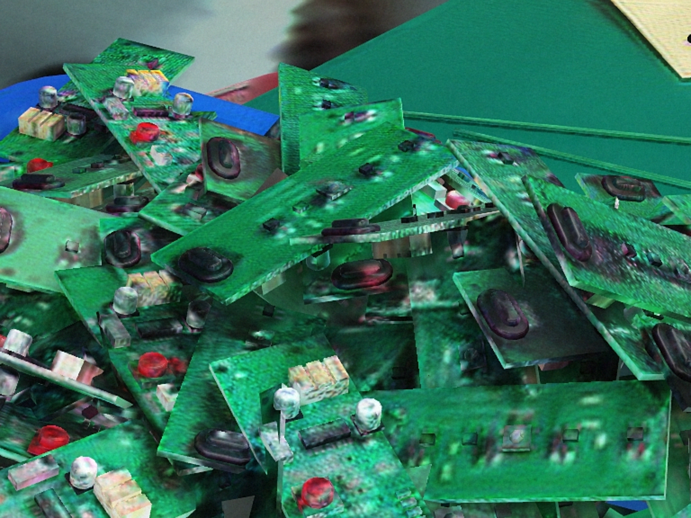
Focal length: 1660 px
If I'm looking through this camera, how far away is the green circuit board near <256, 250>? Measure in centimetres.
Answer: About 37 centimeters from the camera.
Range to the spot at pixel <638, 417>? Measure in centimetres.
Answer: Its depth is about 33 centimeters.
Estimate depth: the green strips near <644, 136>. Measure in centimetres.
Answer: Estimated at 58 centimeters.
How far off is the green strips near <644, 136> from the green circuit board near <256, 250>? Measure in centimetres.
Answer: Around 25 centimeters, point to point.
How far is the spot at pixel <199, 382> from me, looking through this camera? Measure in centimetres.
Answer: Roughly 36 centimeters.
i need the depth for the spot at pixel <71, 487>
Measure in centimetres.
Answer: The spot at pixel <71, 487> sits about 34 centimeters away.
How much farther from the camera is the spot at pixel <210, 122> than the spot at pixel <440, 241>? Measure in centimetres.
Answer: The gap is 6 centimeters.
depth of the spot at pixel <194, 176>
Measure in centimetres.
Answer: Roughly 43 centimeters from the viewpoint.
